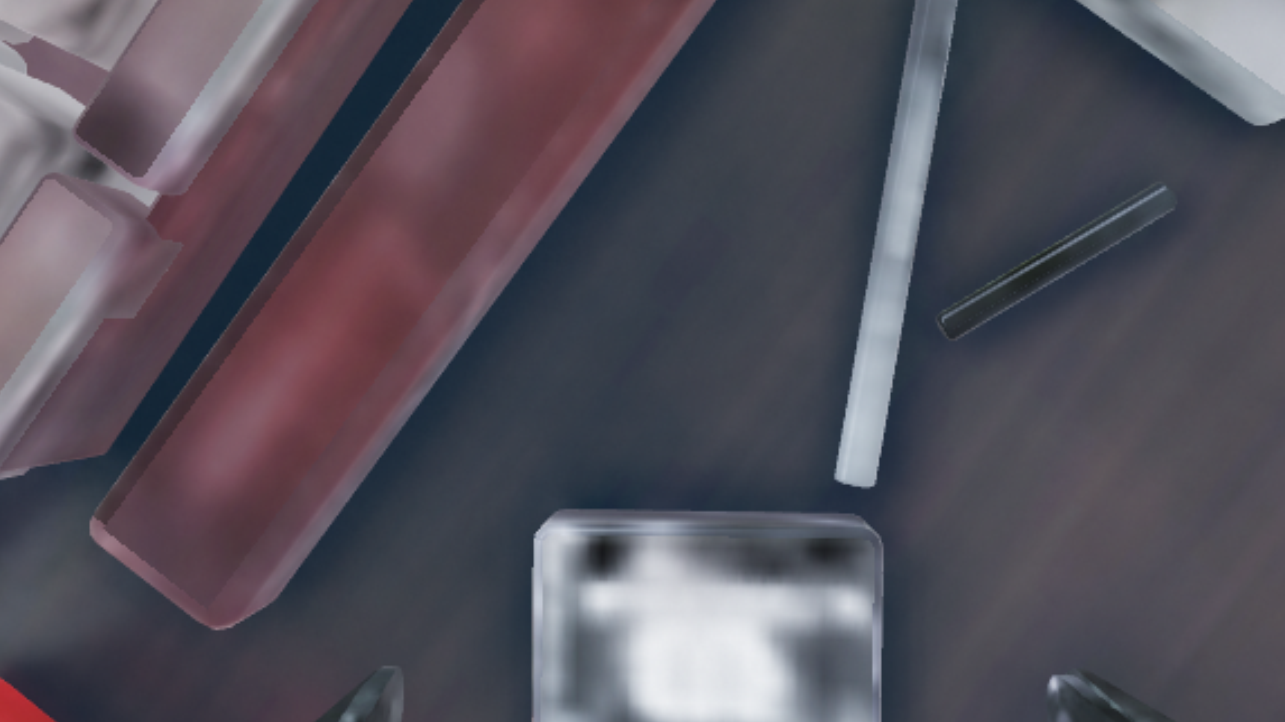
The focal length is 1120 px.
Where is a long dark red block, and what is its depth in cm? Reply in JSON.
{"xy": [335, 339], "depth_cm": 16.7}
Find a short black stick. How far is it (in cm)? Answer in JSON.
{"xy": [1001, 292], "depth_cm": 17.9}
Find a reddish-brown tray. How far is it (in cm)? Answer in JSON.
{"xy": [119, 270], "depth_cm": 15.7}
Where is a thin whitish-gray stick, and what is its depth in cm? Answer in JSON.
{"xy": [893, 283], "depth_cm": 17.9}
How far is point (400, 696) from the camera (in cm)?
13.0
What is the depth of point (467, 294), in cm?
16.7
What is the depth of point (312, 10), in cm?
15.9
